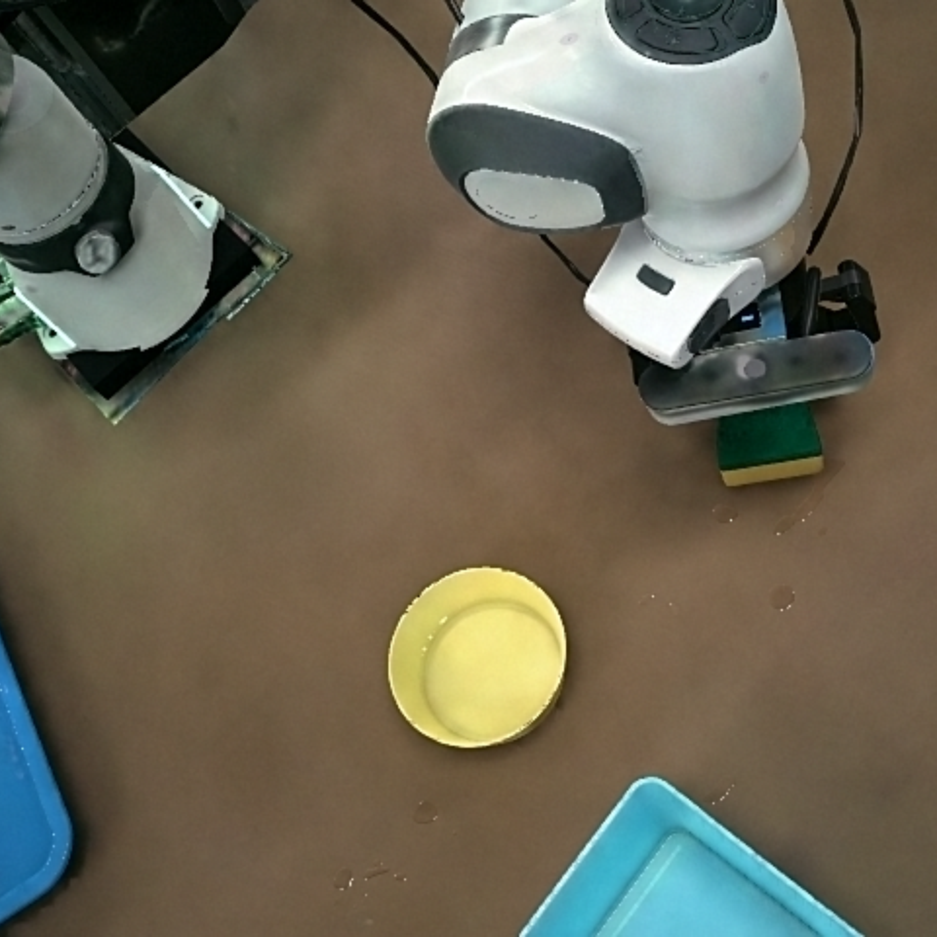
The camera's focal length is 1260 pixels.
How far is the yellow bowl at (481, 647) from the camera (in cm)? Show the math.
True size ≈ 11.7 cm
Edges: (477, 568), (477, 747)
Apparent size = 747 - 568 = 179 px
Depth = focal length × true size / apparent size = 1260 × 11.7 / 179 = 82.4 cm
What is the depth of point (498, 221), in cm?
62.5
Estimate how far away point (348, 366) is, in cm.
98.8
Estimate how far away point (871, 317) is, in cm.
74.7
